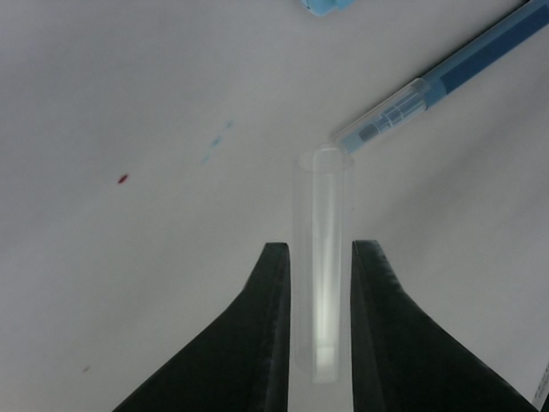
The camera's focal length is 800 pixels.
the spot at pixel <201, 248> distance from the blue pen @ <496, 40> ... 0.132 m
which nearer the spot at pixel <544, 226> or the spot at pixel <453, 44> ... the spot at pixel <453, 44>
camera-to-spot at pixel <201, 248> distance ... 0.279 m
